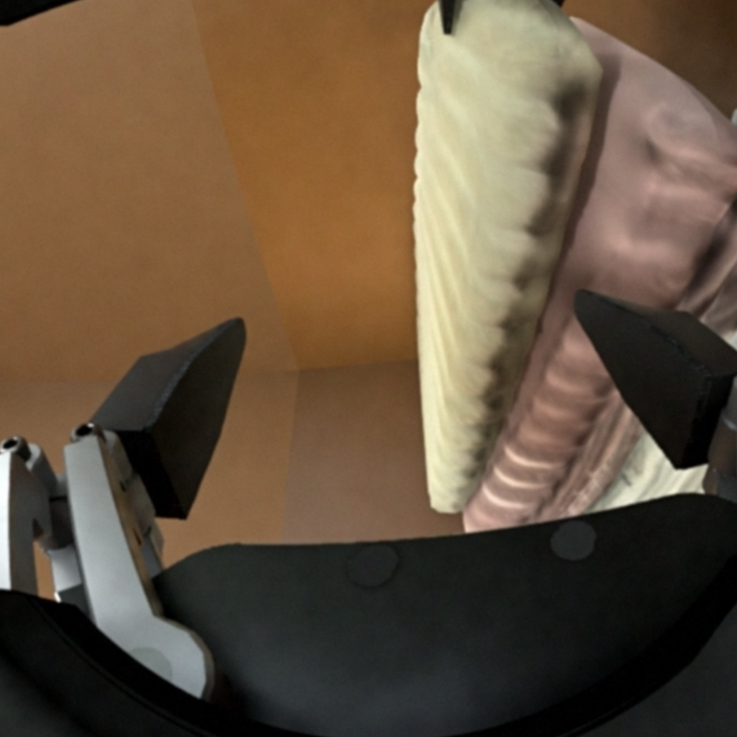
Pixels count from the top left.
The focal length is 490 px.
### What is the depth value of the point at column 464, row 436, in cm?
Roughly 30.5 centimeters.

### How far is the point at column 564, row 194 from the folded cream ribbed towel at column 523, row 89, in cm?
4.9 centimeters

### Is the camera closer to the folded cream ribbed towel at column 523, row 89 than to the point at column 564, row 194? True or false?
True.

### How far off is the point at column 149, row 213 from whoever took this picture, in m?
About 0.433 meters from the camera.

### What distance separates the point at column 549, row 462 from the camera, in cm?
The depth is 30.0 centimeters.

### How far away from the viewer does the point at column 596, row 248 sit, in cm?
Approximately 18.9 centimeters.

